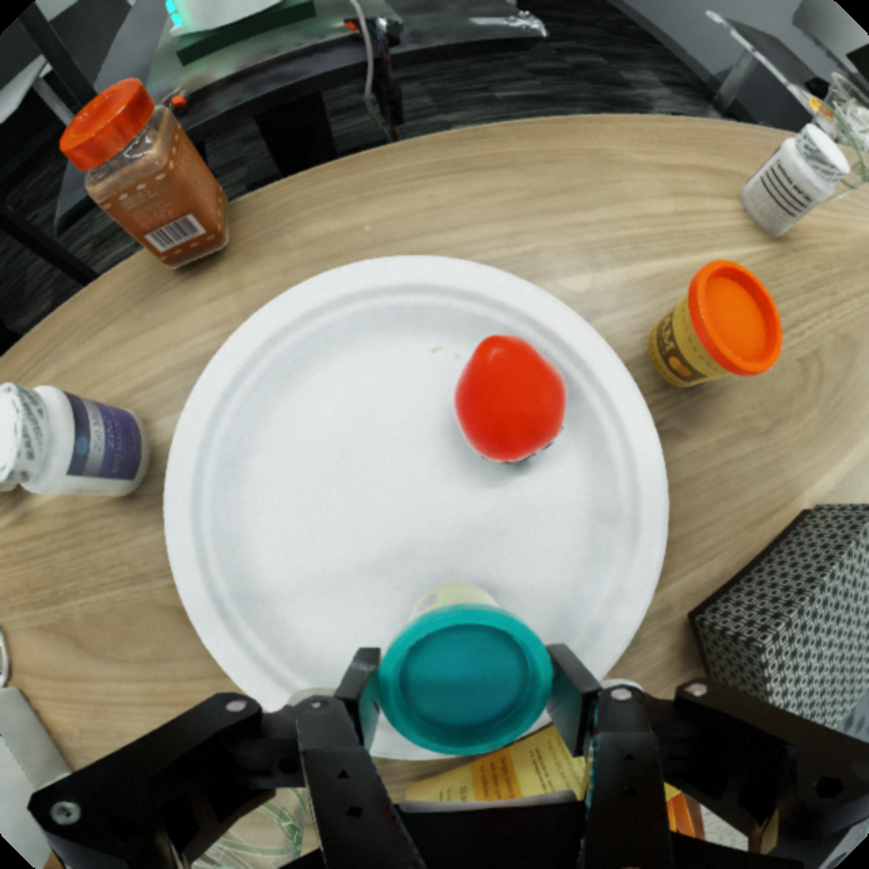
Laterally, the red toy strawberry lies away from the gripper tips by 17 mm to the right.
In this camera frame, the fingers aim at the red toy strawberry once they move up.
